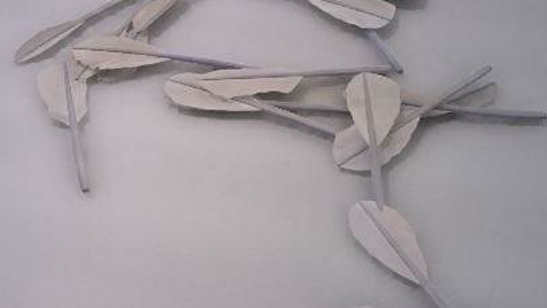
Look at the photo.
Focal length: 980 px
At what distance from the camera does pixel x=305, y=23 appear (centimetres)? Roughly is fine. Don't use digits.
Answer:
thirty-nine centimetres
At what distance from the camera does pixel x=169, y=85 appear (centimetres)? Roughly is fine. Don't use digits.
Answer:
thirty-five centimetres
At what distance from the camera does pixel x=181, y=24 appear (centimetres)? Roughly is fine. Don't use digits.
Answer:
thirty-eight centimetres
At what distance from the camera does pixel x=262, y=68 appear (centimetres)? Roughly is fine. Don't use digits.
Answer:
thirty-six centimetres
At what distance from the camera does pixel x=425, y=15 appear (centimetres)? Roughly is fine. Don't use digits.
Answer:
forty centimetres
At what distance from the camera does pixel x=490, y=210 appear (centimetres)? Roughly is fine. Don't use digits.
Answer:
thirty-two centimetres
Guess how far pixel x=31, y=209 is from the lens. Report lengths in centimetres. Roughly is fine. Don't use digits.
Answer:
thirty-one centimetres
